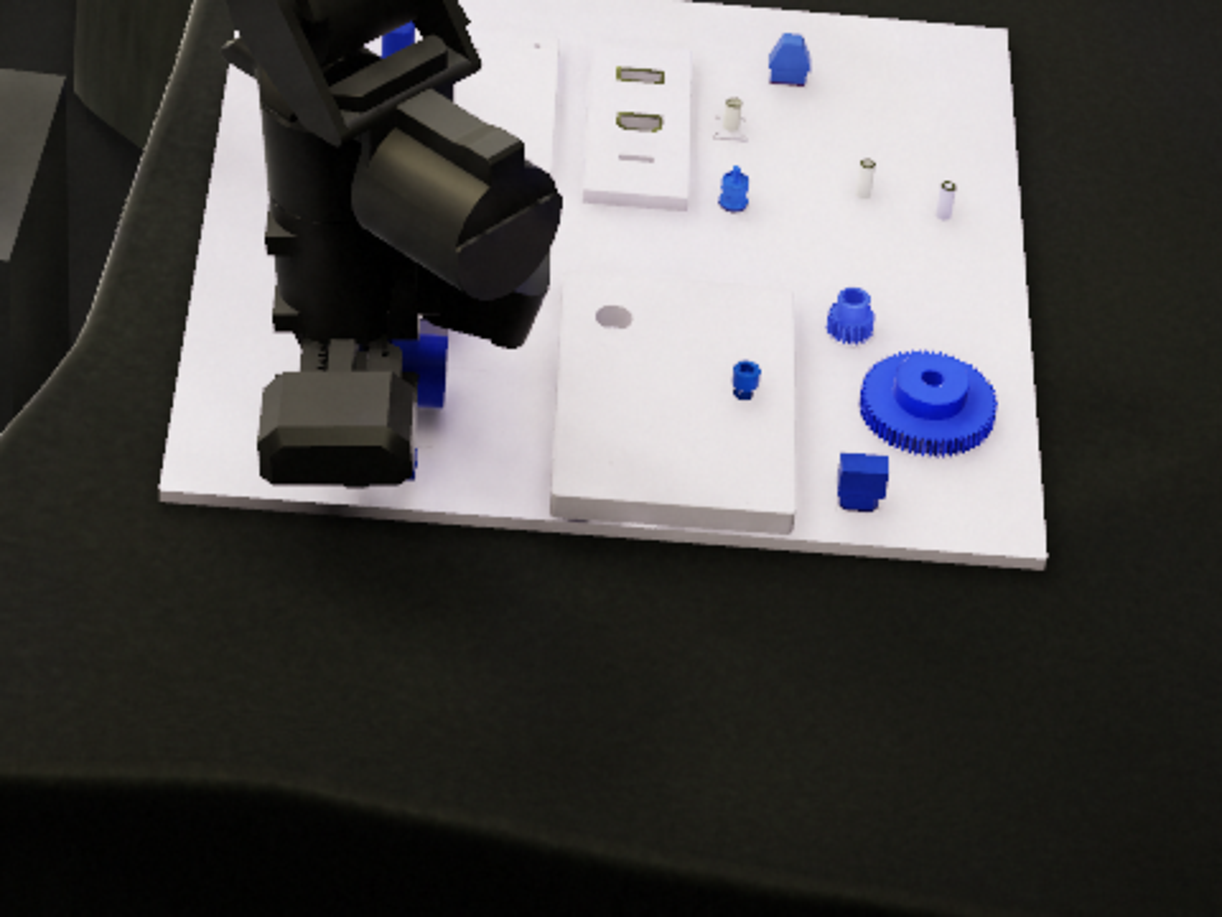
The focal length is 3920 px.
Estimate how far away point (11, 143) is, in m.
1.848
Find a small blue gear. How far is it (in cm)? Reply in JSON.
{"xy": [856, 301], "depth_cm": 179.9}
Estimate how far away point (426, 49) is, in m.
1.535
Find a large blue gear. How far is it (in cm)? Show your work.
Pixel: (966, 401)
Edge pixels: (860, 389), (995, 416)
Apparent size = √((995 - 860)² + (416 - 389)²) = 138 px
True size ≈ 6.1 cm
Distance from the camera = focal length × true size / apparent size = 3920 × 6.1 / 138 = 173.3 cm
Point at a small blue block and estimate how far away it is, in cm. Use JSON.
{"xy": [861, 482], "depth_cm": 170.1}
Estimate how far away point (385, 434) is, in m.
1.563
